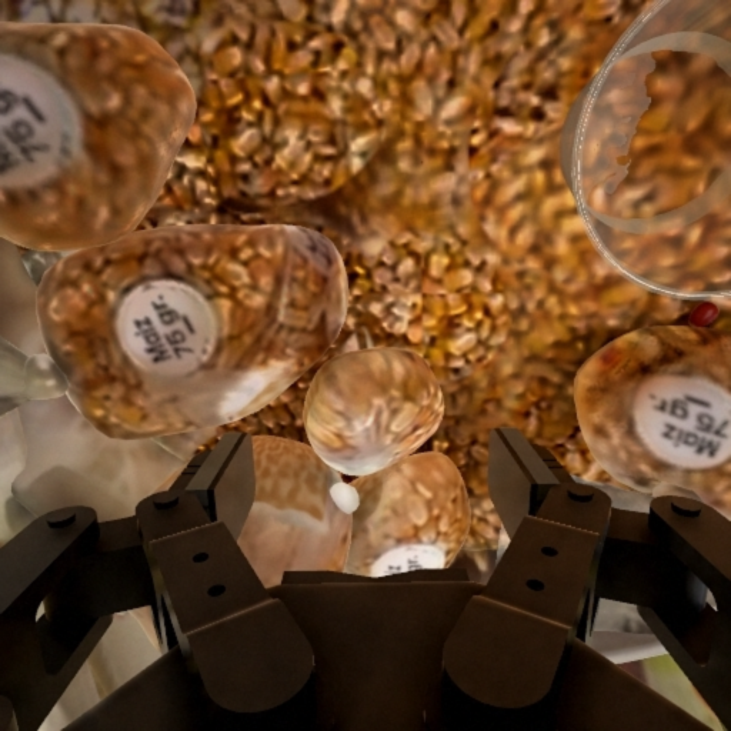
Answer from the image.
The left-right offset of the filled kernel bag at pixel (x=384, y=409) with respect to the end effector is 0.2 inches right.
Getting the TCP in line with the clear plastic cup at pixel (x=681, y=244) takes 3.9 inches right and 2.4 inches up.
The remaining forward travel before the fingers are even with point (x=516, y=19) is 2.2 inches.
To aim the arm at point (x=393, y=301), jog it 0.4 inches right and 1.4 inches up.
In end-effector coordinates, the vertical delta from the gripper's pointing axis to point (x=516, y=19) is 5.3 inches up.
The side of the gripper that point (x=400, y=433) is on is the right.
